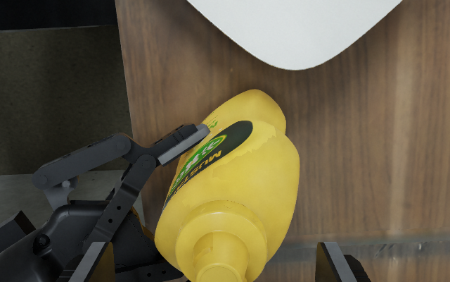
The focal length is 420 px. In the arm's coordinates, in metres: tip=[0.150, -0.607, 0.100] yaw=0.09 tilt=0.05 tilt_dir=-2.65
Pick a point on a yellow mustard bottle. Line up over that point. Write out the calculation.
Yellow mustard bottle: at (234, 145)
Spot straight below the gripper: (216, 243)
Error right in the picture ≈ 0.007 m
Error up in the picture ≈ 0.033 m
Picture right, in the arm's axes = (cos(yaw), sin(yaw)) = (cos(0.09), sin(0.09)) = (0.996, 0.090)
Picture up, in the arm's axes = (-sin(yaw), cos(yaw)) = (-0.090, 0.996)
Move = error right × picture right + error up × picture up = 0.007 × (0.996, 0.090) + 0.033 × (-0.090, 0.996) = (0.004, 0.033) m
New position = tip + move = (0.150, -0.607) + (0.004, 0.033) = (0.154, -0.574) m
Distance to move = √(0.004² + 0.033²) = 0.033 m
Lined up before moving (within 0.02 m)? 0.033 ≥ 0.02, so no
